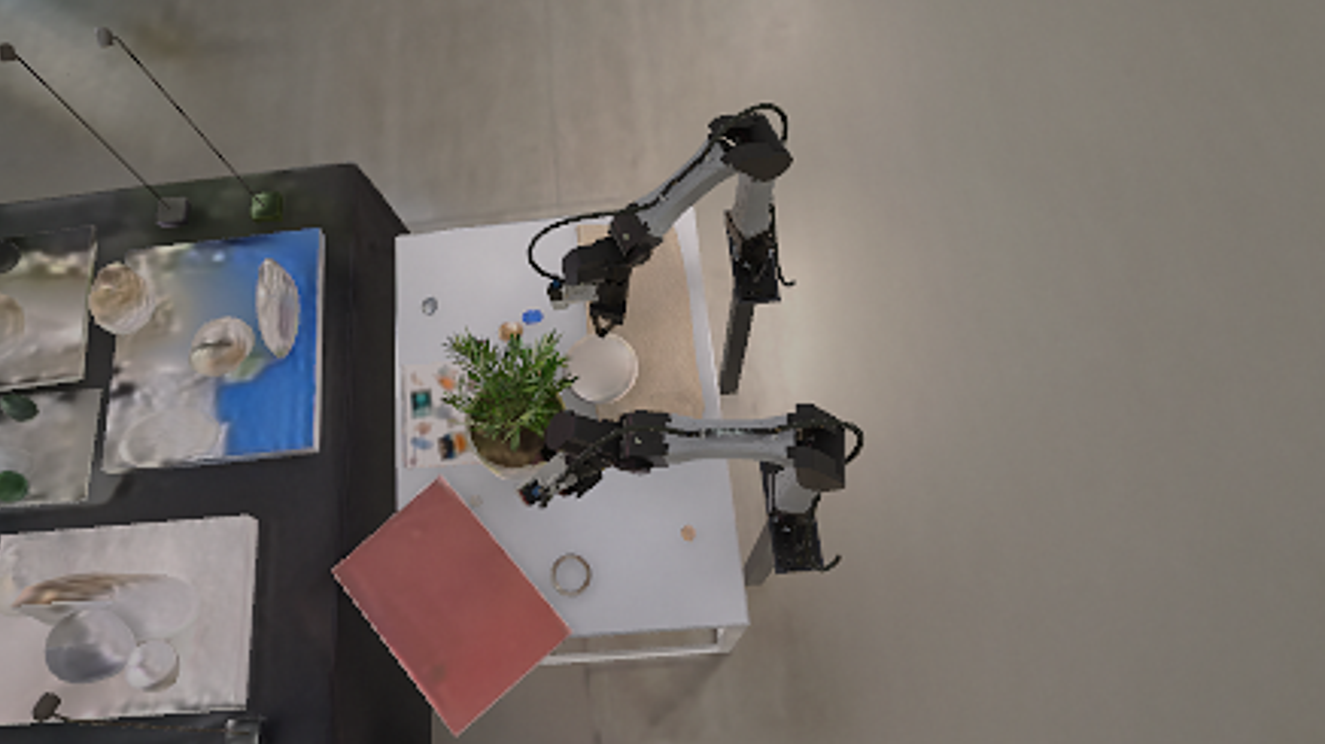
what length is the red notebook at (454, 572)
0.38 m
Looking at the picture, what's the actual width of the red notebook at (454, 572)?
0.26 m
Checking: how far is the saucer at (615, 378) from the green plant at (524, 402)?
0.19 m
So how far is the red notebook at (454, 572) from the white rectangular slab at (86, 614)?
0.62 m
